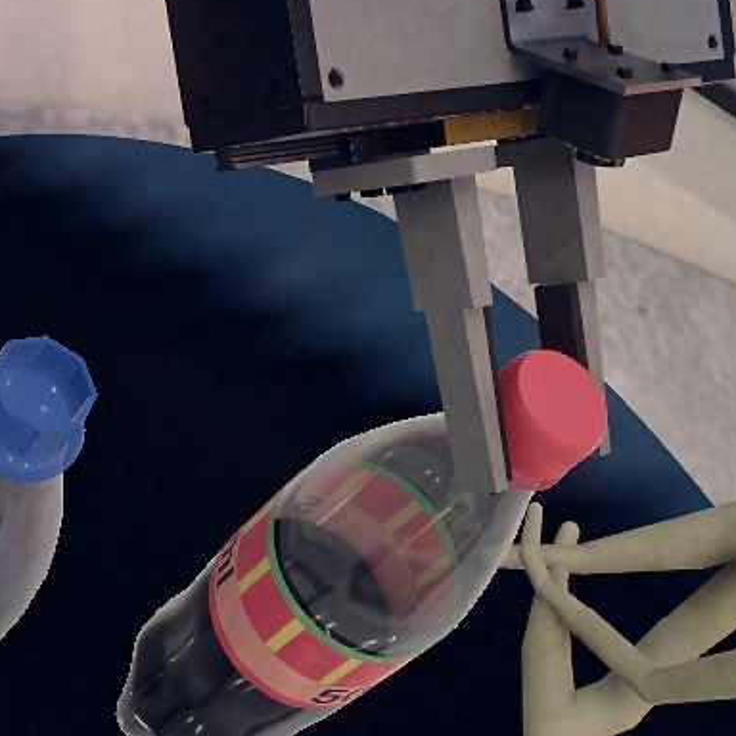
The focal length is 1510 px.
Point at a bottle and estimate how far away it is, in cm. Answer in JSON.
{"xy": [288, 637], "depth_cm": 43.2}
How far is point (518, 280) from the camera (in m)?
1.405
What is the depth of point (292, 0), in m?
0.310
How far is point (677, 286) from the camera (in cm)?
152.8
